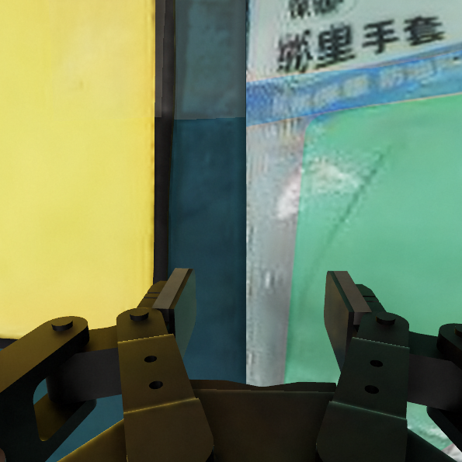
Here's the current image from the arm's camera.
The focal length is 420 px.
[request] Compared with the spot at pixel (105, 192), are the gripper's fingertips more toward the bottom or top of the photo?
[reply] bottom
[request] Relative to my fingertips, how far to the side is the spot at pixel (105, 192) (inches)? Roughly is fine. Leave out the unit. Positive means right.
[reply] -3
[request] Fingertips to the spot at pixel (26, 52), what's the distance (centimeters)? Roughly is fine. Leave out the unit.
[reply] 15
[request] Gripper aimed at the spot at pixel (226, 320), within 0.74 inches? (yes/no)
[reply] no
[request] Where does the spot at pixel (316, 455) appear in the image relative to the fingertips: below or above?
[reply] below
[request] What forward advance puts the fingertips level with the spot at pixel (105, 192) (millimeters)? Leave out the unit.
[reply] 64
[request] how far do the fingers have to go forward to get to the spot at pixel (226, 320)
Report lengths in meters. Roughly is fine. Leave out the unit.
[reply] 0.07
